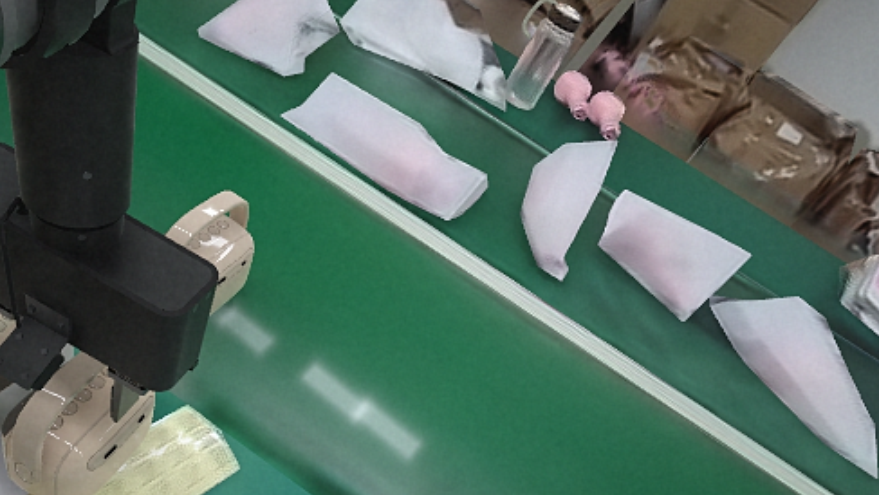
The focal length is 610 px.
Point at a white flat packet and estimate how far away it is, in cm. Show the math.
Pixel: (452, 181)
Endpoints: (310, 94), (472, 202)
Span in the image = √((472 − 310)² + (202 − 94)²) = 195 px
Real span ≈ 30.2 cm
Depth = focal length × real span / span in the image = 610 × 30.2 / 195 = 94.5 cm
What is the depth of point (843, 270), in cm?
124.3
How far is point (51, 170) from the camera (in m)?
0.26
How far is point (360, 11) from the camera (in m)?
1.12
